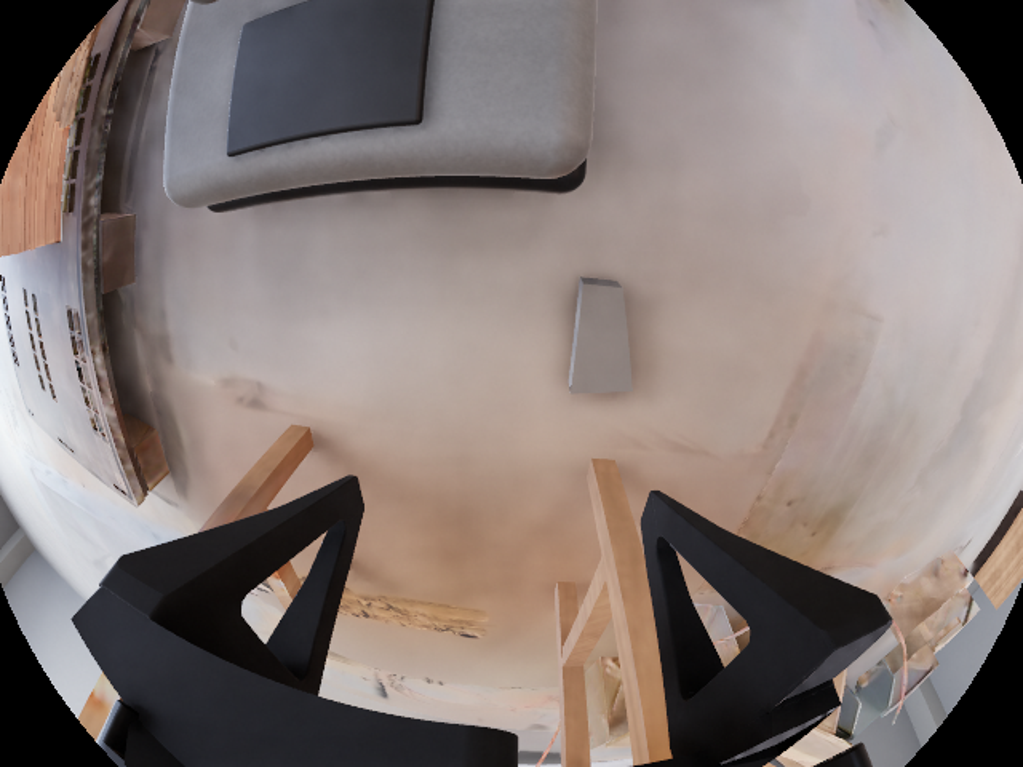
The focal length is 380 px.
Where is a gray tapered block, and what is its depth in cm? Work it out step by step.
Position in the image: (603, 328)
Opposite edges: (596, 278), (601, 392)
Apparent size = sqrt((601 - 596)**2 + (392 - 278)**2) = 114 px
Actual size ~ 15.2 cm
Distance from the camera = focal length * actual size / apparent size = 380 * 15.2 / 114 = 50.7 cm
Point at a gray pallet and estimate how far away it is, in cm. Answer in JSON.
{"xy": [120, 462], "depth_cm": 50.6}
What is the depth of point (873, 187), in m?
0.365
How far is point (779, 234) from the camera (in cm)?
42.6
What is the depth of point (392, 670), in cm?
103.2
